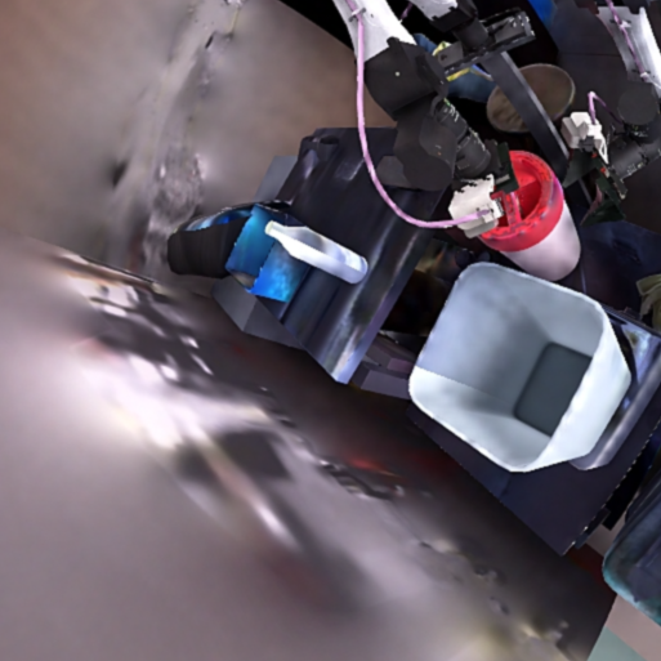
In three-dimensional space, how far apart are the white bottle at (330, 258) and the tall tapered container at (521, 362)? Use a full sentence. Measured point to point, the white bottle at (330, 258) and the tall tapered container at (521, 362) are 38.1 cm apart.
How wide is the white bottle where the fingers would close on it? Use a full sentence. A gripper closing on the white bottle needs an opening of about 5.6 cm.
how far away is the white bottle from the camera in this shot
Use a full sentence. In this image, the depth of the white bottle is roughly 69.6 cm.
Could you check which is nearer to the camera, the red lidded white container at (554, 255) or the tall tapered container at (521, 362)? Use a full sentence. Between the red lidded white container at (554, 255) and the tall tapered container at (521, 362), the one closer to the camera is the tall tapered container.
